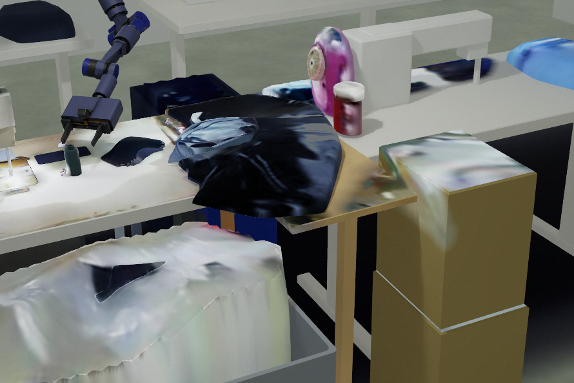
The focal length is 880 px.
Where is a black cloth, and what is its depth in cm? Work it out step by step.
Location: (295, 183)
Opposite edges: (178, 162), (341, 149)
Size in pixels = sqrt((341 - 178)^2 + (162 - 149)^2) = 164 px
Actual size: about 44.4 cm
Depth = focal length * actual size / size in pixels = 880 * 44.4 / 164 = 238.2 cm
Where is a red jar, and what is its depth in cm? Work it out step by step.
Location: (348, 111)
Opposite edges: (333, 116), (362, 116)
Size in pixels = 362 - 333 = 29 px
Actual size: about 8.3 cm
Depth = focal length * actual size / size in pixels = 880 * 8.3 / 29 = 251.9 cm
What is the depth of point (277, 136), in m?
2.440
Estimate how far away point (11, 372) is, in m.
1.694
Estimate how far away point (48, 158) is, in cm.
247.6
